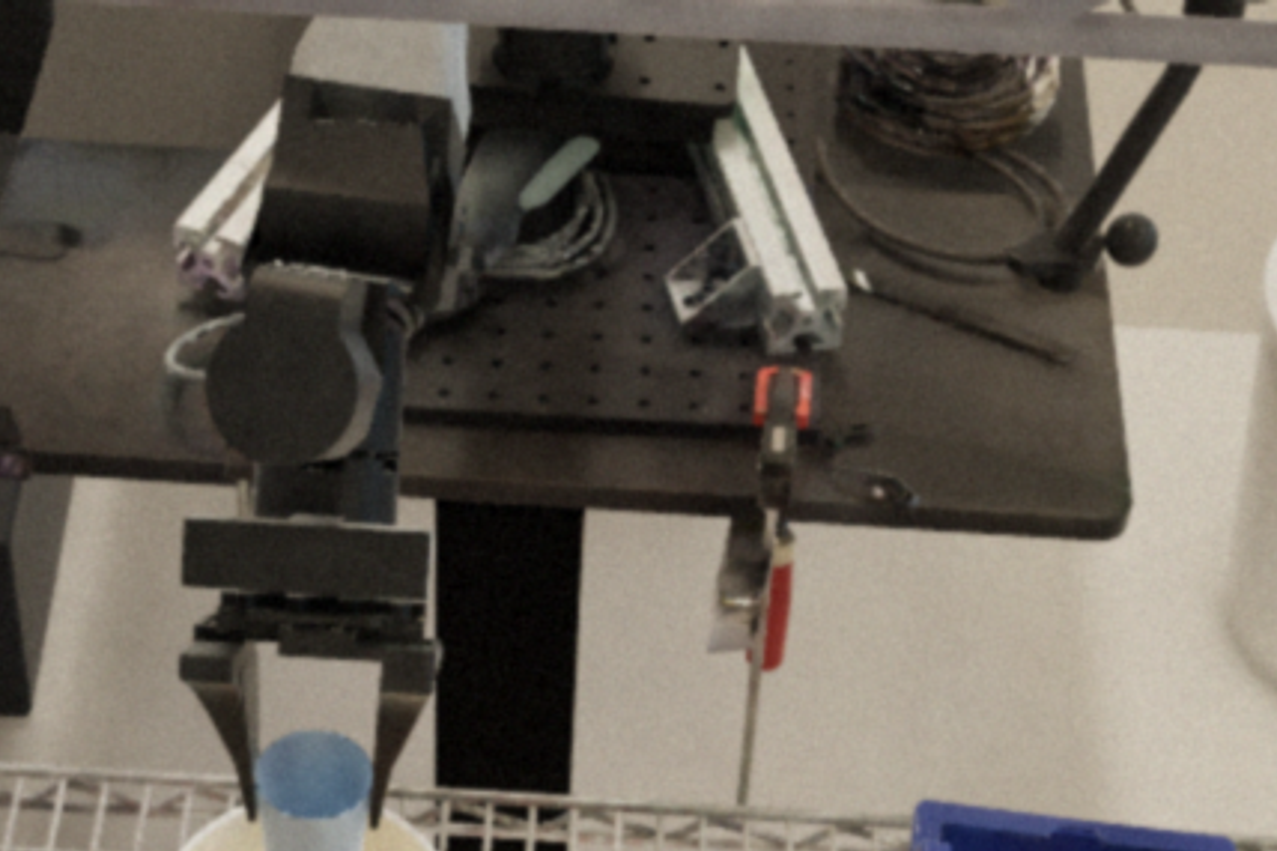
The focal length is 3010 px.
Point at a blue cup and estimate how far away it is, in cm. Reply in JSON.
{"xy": [323, 813], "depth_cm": 128.3}
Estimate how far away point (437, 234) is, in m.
1.157
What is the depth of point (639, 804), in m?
1.403
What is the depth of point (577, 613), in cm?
168.0
